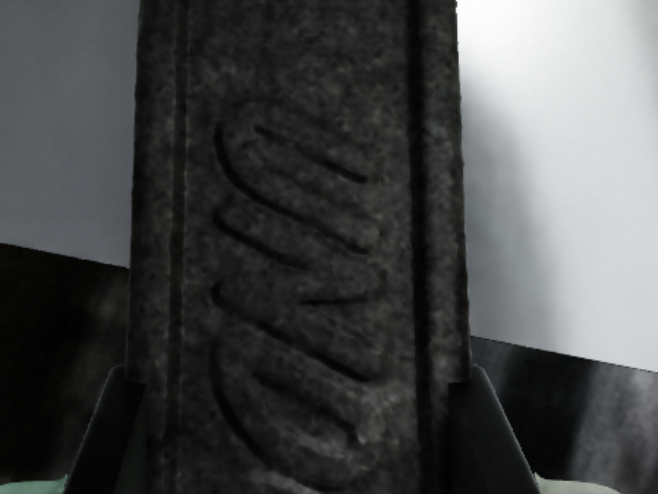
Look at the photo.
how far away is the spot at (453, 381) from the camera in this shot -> 12.1 cm.
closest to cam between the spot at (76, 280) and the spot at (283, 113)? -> The spot at (283, 113).
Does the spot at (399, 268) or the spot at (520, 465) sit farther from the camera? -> The spot at (399, 268).
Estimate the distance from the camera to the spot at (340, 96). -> 13.2 cm.
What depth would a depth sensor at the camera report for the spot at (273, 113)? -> 13.1 cm.
